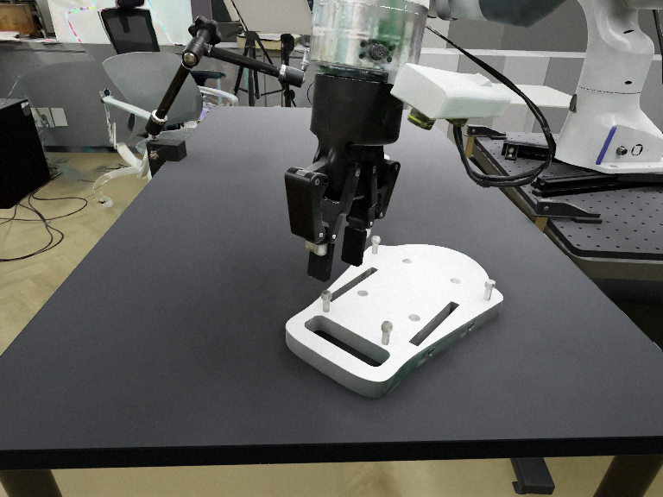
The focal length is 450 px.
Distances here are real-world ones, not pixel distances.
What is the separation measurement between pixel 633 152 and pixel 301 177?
32.78 inches

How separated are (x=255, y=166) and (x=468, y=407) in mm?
705

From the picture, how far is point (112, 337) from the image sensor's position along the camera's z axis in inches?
18.81

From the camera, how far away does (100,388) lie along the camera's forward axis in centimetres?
41.6

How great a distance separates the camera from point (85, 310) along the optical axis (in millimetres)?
517

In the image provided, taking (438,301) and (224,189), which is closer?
(438,301)

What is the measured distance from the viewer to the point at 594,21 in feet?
2.71

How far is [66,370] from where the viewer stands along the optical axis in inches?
17.11

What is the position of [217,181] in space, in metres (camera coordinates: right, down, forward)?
(-0.225, -0.132, 0.886)

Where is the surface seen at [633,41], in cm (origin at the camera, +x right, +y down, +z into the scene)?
(53.6, -36.7, 80.0)

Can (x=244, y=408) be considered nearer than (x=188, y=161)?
Yes

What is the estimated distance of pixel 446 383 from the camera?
1.427 feet

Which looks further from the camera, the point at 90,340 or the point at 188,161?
the point at 188,161

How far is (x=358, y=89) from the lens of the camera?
33.2cm

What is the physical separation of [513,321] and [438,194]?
387mm

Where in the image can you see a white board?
(400, 301)

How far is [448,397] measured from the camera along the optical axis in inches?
16.53

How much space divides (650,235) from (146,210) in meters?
0.83
